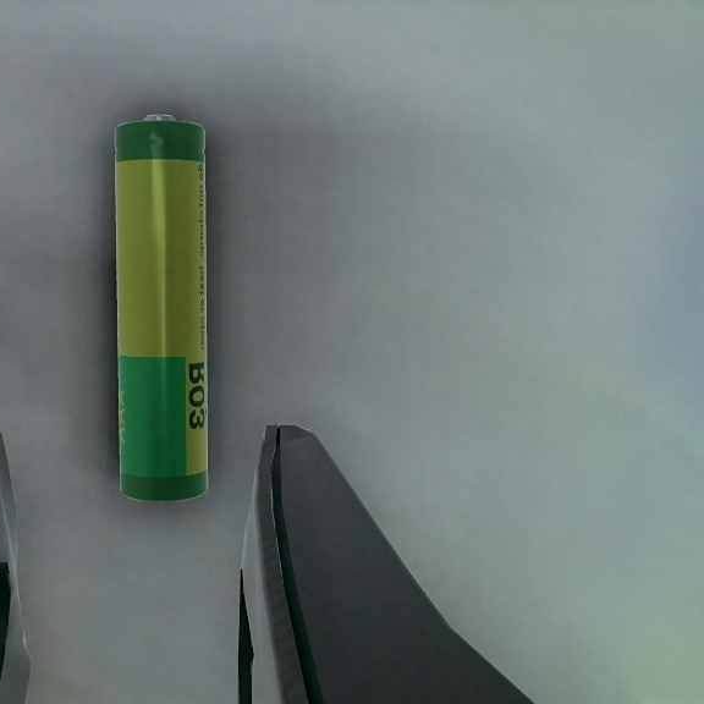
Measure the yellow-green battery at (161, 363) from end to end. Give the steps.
Physical size ≈ 4.3 cm
Endpoints: (159, 115), (163, 500)
Size in the image = sqrt((163 - 159)^2 + (500 - 115)^2) = 385 px
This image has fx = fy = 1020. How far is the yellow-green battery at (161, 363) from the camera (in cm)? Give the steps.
Depth = focal length * physical size / size in the image = 1020 * 4.3 / 385 = 11.4 cm
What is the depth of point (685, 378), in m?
0.125
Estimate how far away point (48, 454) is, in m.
0.124
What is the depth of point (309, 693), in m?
0.049
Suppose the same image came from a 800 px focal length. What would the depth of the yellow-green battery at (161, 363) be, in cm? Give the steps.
Depth = focal length * physical size / size in the image = 800 * 4.3 / 385 = 8.9 cm
